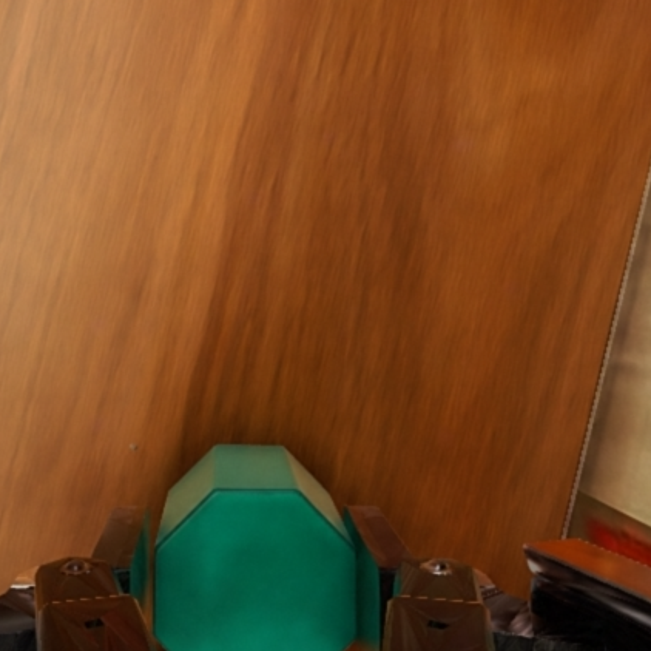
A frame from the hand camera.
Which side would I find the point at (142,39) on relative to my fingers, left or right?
Confirmed: left.
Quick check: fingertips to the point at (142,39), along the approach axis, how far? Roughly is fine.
Around 0.02 m forward.
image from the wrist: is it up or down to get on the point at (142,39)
In the picture, up.
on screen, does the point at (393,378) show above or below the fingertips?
The point at (393,378) appears above the fingertips in the photo.
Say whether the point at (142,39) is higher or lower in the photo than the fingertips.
In the photo, the point at (142,39) appears higher than the fingertips.
